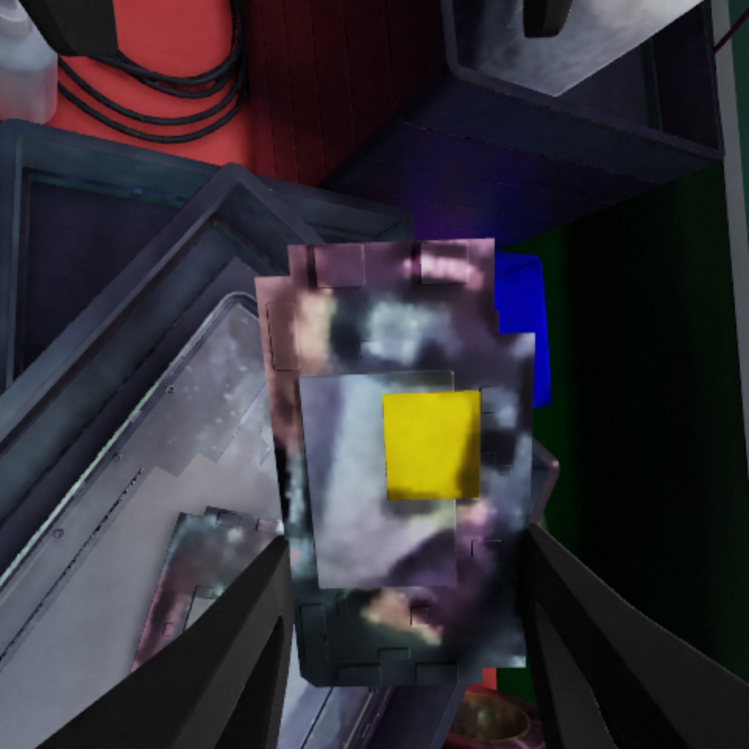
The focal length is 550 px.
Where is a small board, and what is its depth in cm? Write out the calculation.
Pixel: (397, 596)
Opposite edges: (276, 467), (531, 459)
Size in the image = √((531 − 276)² + (467 − 459)²) = 255 px
Real size ≈ 4.7 cm
Distance = focal length × real size ÷ size in the image = 550 × 4.7 ÷ 255 = 10.1 cm
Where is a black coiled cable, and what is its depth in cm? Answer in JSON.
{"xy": [149, 77], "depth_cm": 38.0}
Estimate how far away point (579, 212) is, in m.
0.42
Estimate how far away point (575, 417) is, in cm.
60.6
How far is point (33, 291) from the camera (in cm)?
27.4
